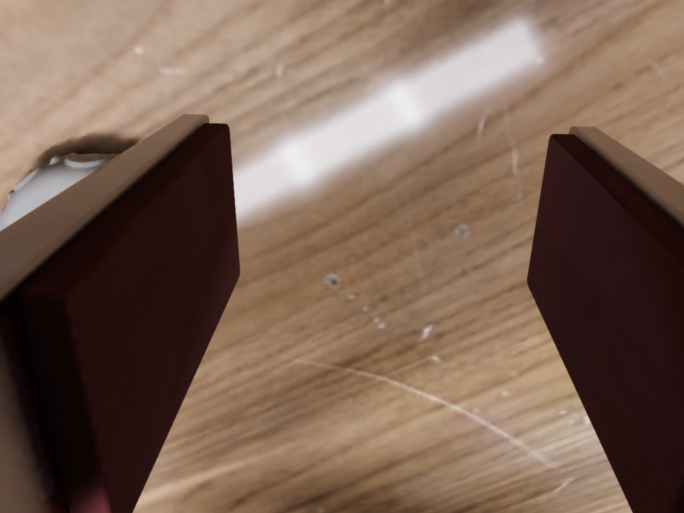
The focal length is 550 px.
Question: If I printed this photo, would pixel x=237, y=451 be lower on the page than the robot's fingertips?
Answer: Yes.

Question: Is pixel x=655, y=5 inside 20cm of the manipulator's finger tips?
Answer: Yes.

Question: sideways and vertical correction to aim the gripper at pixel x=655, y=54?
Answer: 7.5cm right / 0.9cm up.

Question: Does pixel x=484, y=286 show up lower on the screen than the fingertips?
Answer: Yes.

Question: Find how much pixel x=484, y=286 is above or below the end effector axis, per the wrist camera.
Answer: 6.7cm down.

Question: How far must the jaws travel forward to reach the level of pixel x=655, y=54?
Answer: Roughly 8.4cm.

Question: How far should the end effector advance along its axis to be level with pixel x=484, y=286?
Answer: Roughly 8.6cm.

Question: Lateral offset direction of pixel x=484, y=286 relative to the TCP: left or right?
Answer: Right.

